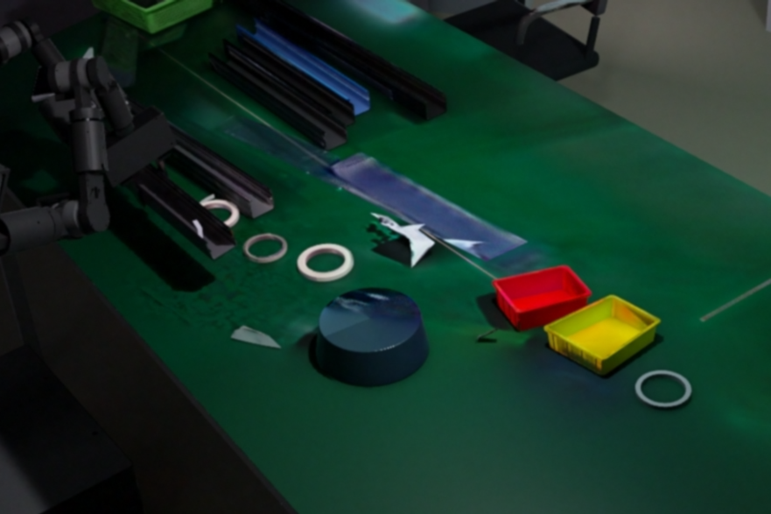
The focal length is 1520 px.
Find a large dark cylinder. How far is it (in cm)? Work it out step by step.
Position in the image: (387, 345)
Endpoints: (317, 337), (427, 337)
Span in pixels = 427 - 317 = 110 px
Physical span ~ 19.5 cm
Depth = focal length * physical span / span in pixels = 1520 * 19.5 / 110 = 269.5 cm
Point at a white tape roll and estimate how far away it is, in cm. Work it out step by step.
Position in the image: (337, 275)
Endpoints: (297, 262), (353, 262)
Span in pixels = 353 - 297 = 56 px
Physical span ~ 10.9 cm
Depth = focal length * physical span / span in pixels = 1520 * 10.9 / 56 = 295.9 cm
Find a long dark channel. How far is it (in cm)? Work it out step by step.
Position in the image: (161, 195)
Endpoints: (171, 225), (194, 198)
Span in pixels = sqrt((194 - 171)**2 + (225 - 198)**2) = 35 px
Physical span ~ 7.1 cm
Depth = focal length * physical span / span in pixels = 1520 * 7.1 / 35 = 308.3 cm
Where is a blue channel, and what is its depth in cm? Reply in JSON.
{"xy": [322, 70], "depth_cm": 351.0}
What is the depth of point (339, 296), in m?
2.745
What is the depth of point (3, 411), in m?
3.419
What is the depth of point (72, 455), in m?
3.274
